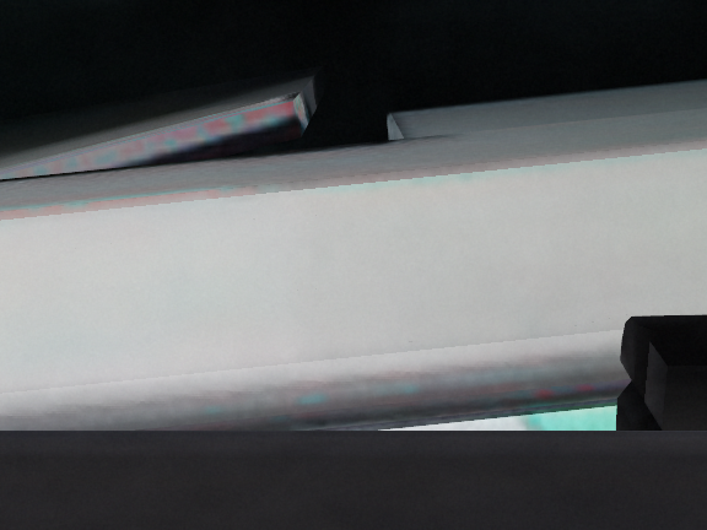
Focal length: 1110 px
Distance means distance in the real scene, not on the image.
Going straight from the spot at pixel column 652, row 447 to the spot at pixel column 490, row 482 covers 1.2 centimetres.
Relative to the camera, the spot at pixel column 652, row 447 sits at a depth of 6.7 centimetres.
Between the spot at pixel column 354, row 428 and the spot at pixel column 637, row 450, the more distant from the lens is the spot at pixel column 354, row 428.
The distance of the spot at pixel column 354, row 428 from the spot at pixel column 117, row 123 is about 48.8 centimetres.
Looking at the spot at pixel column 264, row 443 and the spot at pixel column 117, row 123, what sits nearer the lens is the spot at pixel column 264, row 443.
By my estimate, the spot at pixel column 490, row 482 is 6.2 centimetres from the camera.
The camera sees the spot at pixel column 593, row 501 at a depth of 6.0 centimetres.
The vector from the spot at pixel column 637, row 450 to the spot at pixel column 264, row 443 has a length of 2.2 centimetres.
